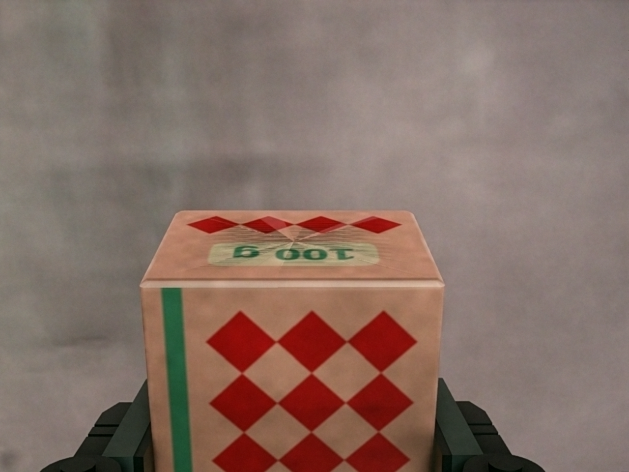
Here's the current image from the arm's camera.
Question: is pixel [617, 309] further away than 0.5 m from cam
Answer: No.

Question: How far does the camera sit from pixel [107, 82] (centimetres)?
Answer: Depth: 21.9 cm.

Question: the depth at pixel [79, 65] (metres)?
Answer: Estimated at 0.216 m.

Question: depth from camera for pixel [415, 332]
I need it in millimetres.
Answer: Pixel [415, 332] sits about 116 mm away.

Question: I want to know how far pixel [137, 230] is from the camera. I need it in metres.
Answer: It's roughly 0.246 m from the lens.

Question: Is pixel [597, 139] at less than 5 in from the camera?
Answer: No.

